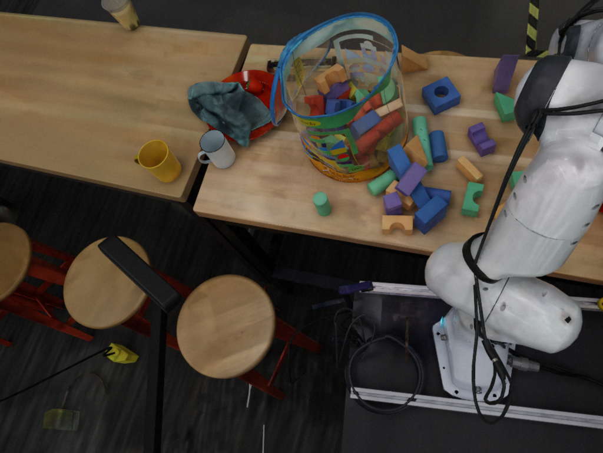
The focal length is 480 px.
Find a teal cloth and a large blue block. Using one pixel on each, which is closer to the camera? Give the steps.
Teal cloth: at (243, 119), depth ≈ 135.8 cm
Large blue block: at (433, 213), depth ≈ 112.4 cm
Compare the depths: 112.4 < 135.8
Answer: large blue block
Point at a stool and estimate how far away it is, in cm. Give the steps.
Pixel: (217, 320)
Edge pixels: (224, 378), (255, 282)
Apparent span = √((255 − 224)² + (378 − 282)²) = 101 px
Real span ≈ 31.5 cm
Distance from the camera = focal length × real span / apparent span = 480 × 31.5 / 101 = 149.7 cm
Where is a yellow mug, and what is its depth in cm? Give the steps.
Pixel: (165, 170)
Edge pixels: (142, 146), (180, 173)
Apparent span = √((180 − 142)² + (173 − 146)²) = 47 px
Real span ≈ 12.8 cm
Distance from the camera = focal length × real span / apparent span = 480 × 12.8 / 47 = 130.7 cm
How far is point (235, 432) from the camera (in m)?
2.10
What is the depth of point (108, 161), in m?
1.48
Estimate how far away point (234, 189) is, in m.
1.35
